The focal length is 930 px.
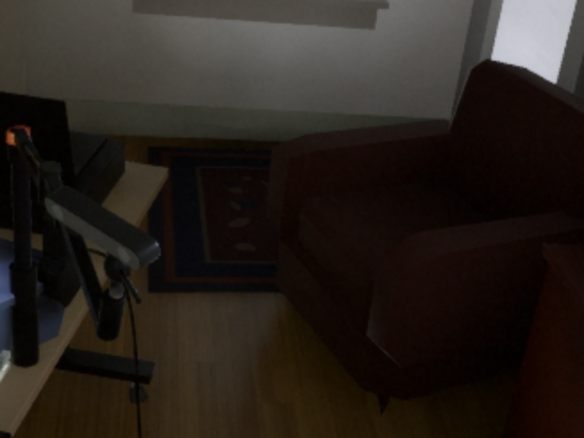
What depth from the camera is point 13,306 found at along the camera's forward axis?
1.68m

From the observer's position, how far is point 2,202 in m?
2.11

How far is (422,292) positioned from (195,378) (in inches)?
31.34

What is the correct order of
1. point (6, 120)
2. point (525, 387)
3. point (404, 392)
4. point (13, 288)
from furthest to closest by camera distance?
point (404, 392)
point (525, 387)
point (6, 120)
point (13, 288)

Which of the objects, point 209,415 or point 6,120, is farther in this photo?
point 209,415

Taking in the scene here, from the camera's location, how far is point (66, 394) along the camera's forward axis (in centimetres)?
277.6

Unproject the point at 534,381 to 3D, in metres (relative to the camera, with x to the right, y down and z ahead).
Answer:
(0.638, 0.427, 2.447)

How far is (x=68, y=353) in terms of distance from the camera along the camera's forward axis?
274.7 cm

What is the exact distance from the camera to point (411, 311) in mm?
2551

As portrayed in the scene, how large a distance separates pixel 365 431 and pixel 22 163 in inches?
60.92

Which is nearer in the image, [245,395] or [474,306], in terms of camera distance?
[474,306]

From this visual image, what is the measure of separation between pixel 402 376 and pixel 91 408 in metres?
0.91

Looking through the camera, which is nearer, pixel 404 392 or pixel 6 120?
pixel 6 120

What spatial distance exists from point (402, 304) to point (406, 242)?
0.18m

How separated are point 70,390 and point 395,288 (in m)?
1.03

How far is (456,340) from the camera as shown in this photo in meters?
2.69

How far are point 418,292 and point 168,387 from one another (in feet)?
2.76

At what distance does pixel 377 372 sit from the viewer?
2724 millimetres

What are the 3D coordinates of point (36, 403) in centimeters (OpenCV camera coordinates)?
(-74.0, 53.3, 273.2)

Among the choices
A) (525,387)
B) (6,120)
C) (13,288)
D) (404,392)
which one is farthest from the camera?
(404,392)

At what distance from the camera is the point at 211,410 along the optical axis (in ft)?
9.07

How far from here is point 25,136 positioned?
4.924 feet

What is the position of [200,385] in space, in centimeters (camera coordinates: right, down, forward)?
(-27.7, 50.6, 286.0)
